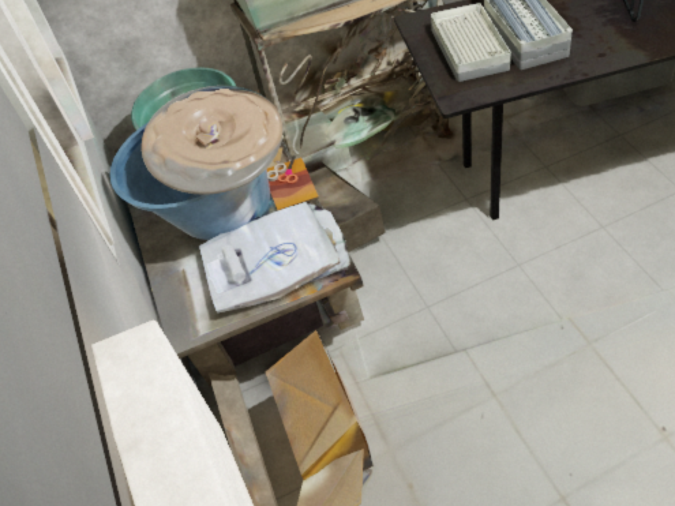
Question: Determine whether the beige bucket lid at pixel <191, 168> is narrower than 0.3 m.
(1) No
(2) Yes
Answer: (1) No

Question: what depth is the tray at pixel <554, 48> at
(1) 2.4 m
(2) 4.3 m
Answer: (1) 2.4 m

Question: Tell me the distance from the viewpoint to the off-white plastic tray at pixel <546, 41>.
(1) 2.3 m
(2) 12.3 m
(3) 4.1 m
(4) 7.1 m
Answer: (1) 2.3 m

